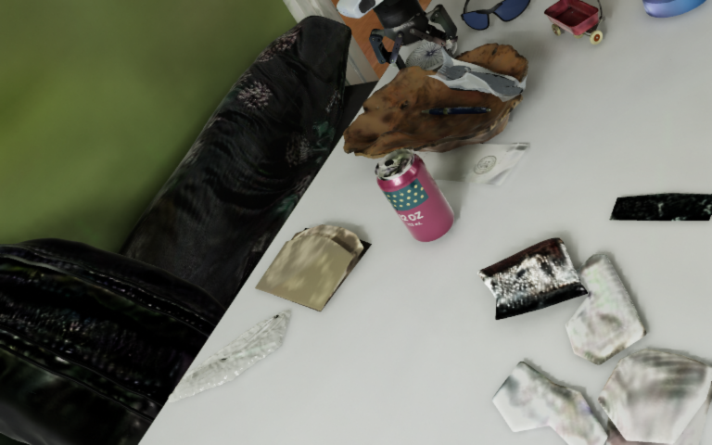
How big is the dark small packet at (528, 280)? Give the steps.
Actual size: about 9.2 cm
Opposite edges: (494, 294), (572, 264)
Apparent size = sqrt((572 - 494)^2 + (294 - 264)^2) = 84 px
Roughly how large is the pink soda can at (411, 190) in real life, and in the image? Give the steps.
Actual size: about 13.1 cm
Opposite edges: (387, 154), (442, 236)
Apparent size = sqrt((442 - 387)^2 + (236 - 154)^2) = 99 px
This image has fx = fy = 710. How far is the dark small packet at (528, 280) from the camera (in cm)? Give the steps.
Distance = focal length * actual size / apparent size = 710 * 9.2 / 84 = 77.8 cm
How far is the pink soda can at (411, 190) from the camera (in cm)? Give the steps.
Distance = focal length * actual size / apparent size = 710 * 13.1 / 99 = 93.9 cm
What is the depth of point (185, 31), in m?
1.719
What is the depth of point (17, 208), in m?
1.428
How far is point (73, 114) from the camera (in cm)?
151.3
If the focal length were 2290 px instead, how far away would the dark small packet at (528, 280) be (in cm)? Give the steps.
Distance = focal length * actual size / apparent size = 2290 * 9.2 / 84 = 250.8 cm
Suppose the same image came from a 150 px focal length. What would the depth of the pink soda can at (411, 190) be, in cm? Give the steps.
Distance = focal length * actual size / apparent size = 150 * 13.1 / 99 = 19.8 cm
